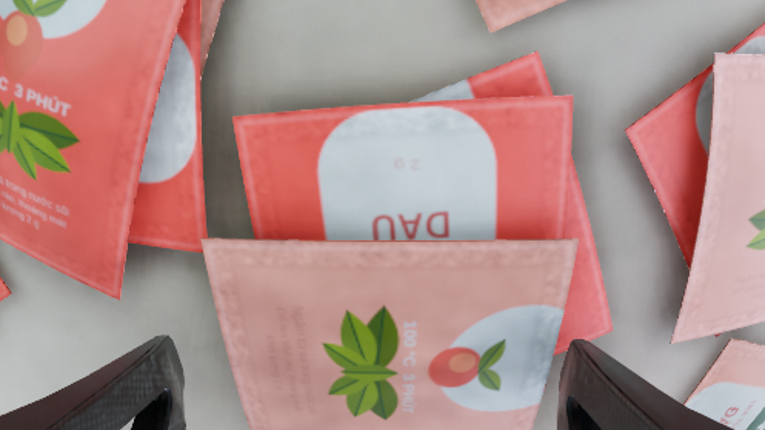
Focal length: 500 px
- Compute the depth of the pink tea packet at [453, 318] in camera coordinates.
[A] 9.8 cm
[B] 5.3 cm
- A
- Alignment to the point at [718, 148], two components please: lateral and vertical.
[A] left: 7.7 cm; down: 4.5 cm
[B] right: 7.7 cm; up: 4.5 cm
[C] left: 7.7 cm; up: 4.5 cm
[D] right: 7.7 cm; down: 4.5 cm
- B
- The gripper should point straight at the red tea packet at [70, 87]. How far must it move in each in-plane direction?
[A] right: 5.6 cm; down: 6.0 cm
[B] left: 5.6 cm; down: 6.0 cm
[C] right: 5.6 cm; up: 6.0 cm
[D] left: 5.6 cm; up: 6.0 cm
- D
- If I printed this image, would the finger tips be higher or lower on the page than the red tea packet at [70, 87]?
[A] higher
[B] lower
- B
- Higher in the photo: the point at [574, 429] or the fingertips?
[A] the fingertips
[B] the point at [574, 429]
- A
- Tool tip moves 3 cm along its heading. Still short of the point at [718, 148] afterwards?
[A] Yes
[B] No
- B
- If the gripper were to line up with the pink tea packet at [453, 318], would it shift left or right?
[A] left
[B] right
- B
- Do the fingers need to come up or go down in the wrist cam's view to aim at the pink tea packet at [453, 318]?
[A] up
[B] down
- A
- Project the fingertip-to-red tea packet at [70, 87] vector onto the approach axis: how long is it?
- 0.8 cm
